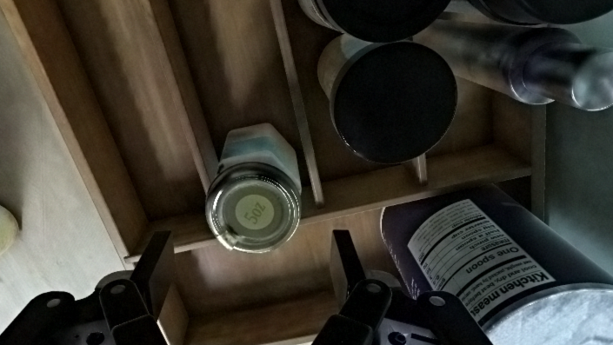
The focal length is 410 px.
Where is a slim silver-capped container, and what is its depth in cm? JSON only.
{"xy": [599, 82], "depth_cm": 11.1}
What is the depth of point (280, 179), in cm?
20.1
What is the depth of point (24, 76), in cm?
26.7
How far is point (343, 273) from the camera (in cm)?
14.9
